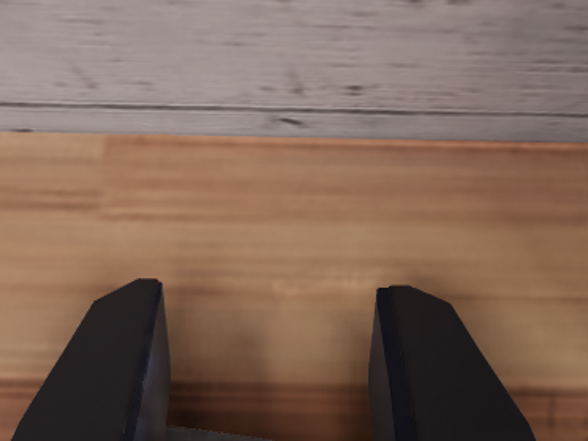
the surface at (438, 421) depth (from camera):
10.8 cm.
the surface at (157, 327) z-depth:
12.8 cm.
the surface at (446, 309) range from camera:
13.0 cm.
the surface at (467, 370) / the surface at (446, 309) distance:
1.5 cm.
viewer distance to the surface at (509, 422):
10.8 cm.
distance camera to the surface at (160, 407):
13.0 cm.
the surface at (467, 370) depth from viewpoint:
11.6 cm.
